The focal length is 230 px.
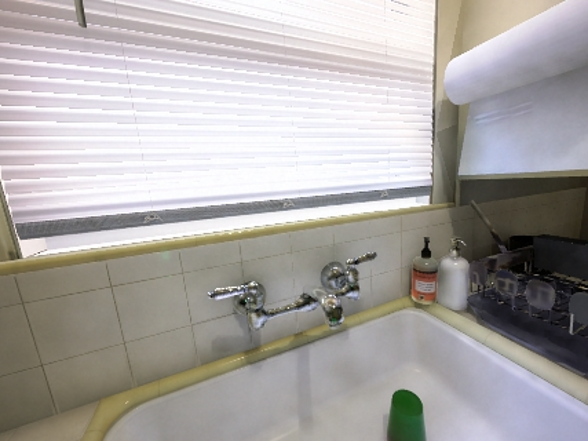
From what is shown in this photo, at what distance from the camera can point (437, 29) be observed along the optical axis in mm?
581

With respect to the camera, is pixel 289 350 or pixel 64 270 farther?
pixel 289 350

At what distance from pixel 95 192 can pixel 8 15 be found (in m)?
0.258

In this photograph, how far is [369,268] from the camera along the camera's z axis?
60.2 cm

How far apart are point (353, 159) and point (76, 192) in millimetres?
532

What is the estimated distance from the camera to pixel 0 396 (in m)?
0.403

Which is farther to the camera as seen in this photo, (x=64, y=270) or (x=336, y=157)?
(x=336, y=157)

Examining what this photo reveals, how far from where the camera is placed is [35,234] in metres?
0.399

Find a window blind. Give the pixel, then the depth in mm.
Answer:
(110,150), 414 mm

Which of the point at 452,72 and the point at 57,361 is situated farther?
the point at 452,72

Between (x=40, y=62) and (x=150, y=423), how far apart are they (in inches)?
24.52

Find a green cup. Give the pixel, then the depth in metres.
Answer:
(404, 411), 0.413 metres

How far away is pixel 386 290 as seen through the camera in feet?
2.071

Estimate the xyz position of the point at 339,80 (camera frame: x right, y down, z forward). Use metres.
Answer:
(0.111, -0.324, 0.520)

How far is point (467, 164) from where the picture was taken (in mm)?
569

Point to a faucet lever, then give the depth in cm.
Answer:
(216,296), 39.7 cm

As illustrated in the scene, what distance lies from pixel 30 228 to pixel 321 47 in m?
0.621

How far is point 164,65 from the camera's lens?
422mm

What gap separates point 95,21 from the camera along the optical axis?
0.388m

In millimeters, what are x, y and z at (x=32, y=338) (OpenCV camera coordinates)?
(-410, 187, 404)

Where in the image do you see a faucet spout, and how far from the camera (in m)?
(333, 319), 0.293 m

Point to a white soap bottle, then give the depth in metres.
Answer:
(455, 294), 0.565 metres
